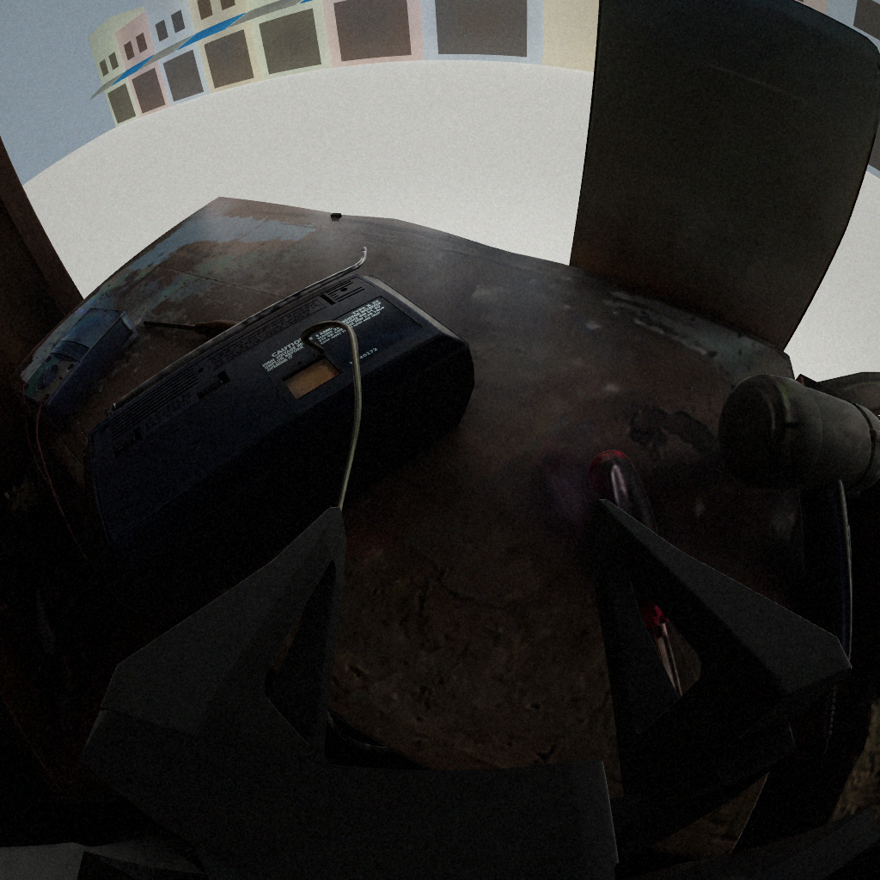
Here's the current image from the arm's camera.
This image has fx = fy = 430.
Approach-axis distance from fingertips to the surface at [375, 699], please.
The surface at [375, 699] is 0.6cm ahead.
Approach-axis distance from fingertips to the surface at [809, 459], please.
The surface at [809, 459] is 6.3cm ahead.
Approach-axis distance from fingertips to the surface at [728, 255], please.
The surface at [728, 255] is 30.5cm ahead.
